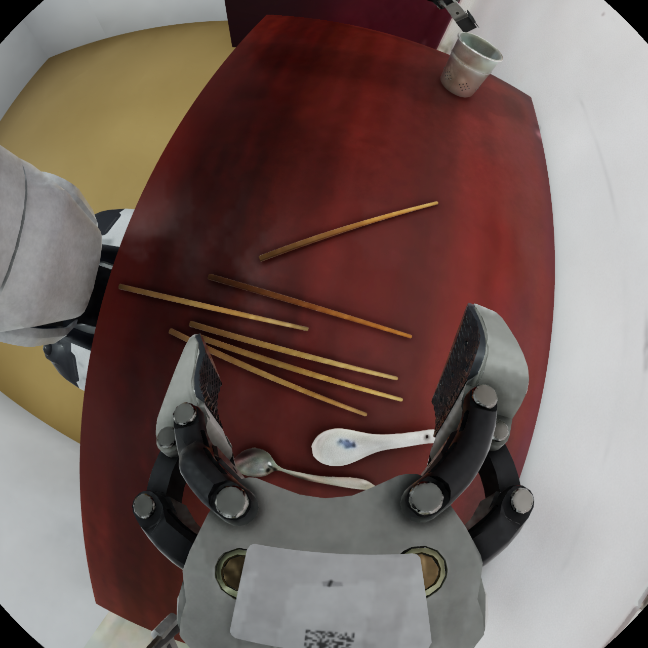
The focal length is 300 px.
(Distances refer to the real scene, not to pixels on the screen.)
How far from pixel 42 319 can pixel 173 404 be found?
32.5 cm

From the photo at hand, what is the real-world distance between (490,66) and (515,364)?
0.527 meters

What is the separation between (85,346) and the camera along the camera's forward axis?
66.6 centimetres

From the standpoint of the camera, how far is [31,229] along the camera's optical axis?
18.8 centimetres

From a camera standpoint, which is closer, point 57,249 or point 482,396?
point 482,396

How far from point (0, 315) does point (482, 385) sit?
1.328 feet

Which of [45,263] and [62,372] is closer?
[45,263]

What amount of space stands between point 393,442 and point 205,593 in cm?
28.9

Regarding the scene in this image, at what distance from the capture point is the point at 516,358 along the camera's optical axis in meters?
0.074

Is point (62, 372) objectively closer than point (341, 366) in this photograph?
No

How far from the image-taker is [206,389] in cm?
10.6

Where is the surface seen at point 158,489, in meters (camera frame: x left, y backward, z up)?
(0.051, -0.072, -0.051)

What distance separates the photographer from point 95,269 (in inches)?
13.52

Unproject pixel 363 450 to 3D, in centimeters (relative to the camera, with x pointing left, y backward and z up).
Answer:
(-4.4, -30.7, -14.1)

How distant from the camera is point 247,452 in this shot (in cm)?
29.9

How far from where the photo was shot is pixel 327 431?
30.0 centimetres

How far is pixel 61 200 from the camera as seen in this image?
0.224 metres
